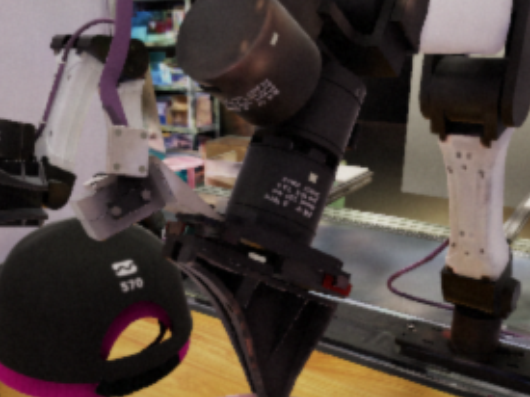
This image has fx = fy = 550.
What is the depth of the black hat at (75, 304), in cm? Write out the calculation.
True size ≈ 14.2 cm
Endpoints: (53, 221), (97, 383)
Size in the image = sqrt((97 - 53)^2 + (383 - 221)^2) = 168 px
Depth = focal length * true size / size in the image = 550 * 14.2 / 168 = 46.5 cm
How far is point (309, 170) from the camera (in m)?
0.313
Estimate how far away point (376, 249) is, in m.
1.160
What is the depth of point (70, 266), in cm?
42.9
